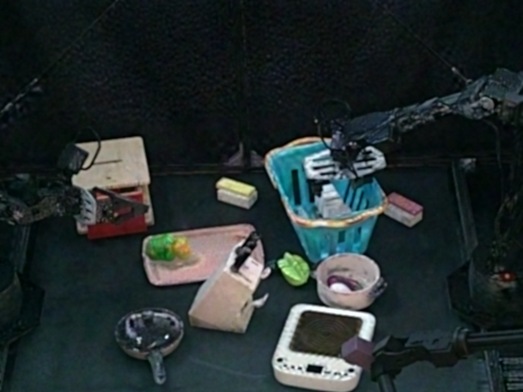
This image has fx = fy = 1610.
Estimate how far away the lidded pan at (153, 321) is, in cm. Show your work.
Actual size ≈ 11.8 cm
Edge pixels: (116, 329), (182, 329)
Size in pixels = 182 - 116 = 66 px
Depth = focal length * actual size / size in pixels = 1610 * 11.8 / 66 = 287.8 cm
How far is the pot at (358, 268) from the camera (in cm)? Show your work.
Actual size ≈ 12.0 cm
Edge pixels: (319, 295), (376, 266)
Size in pixels = sqrt((376 - 319)^2 + (295 - 266)^2) = 64 px
Depth = focal length * actual size / size in pixels = 1610 * 12.0 / 64 = 301.9 cm
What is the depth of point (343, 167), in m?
2.949
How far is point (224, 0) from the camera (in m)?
3.042
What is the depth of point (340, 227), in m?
2.965
